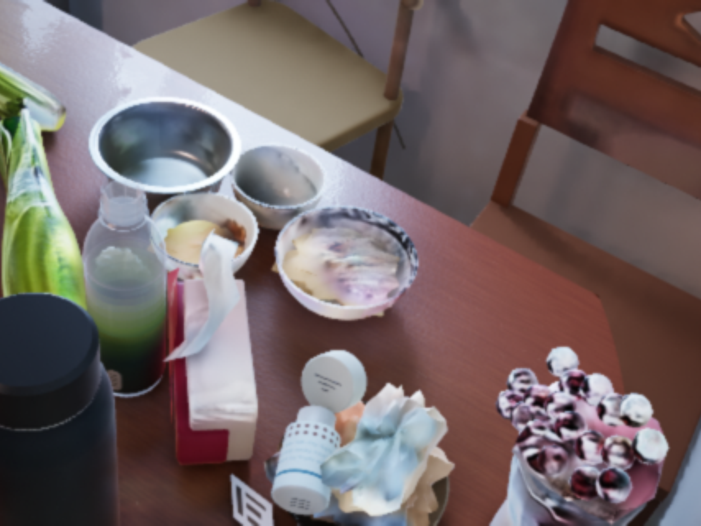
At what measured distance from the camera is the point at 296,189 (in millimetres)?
1117

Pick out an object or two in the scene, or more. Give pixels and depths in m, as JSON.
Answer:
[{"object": "green plastic bottle", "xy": [117, 253], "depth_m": 0.770}, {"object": "red tissue pack", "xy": [225, 434], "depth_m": 0.831}]

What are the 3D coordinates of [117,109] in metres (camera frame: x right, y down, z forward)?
(-0.271, -0.178, 1.095)

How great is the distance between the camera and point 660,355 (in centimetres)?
146.7

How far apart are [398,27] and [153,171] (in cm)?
74.4

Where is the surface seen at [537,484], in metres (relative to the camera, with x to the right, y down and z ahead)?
(0.145, 0.171, 0.728)

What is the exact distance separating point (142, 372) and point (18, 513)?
0.252m

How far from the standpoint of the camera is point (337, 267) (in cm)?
100.5

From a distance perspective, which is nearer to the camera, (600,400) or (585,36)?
(600,400)

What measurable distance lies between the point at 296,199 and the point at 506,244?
1.899 ft

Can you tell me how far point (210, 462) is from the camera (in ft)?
2.829

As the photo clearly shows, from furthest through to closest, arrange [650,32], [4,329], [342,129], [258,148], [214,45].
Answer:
[214,45] > [342,129] > [650,32] > [258,148] > [4,329]

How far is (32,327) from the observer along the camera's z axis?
589 millimetres

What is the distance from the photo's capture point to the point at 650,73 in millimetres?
1432

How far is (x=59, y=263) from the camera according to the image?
916 millimetres

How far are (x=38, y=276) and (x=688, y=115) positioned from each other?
99.1 centimetres

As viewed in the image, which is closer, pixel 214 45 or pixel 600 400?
pixel 600 400

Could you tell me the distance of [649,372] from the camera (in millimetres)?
1440
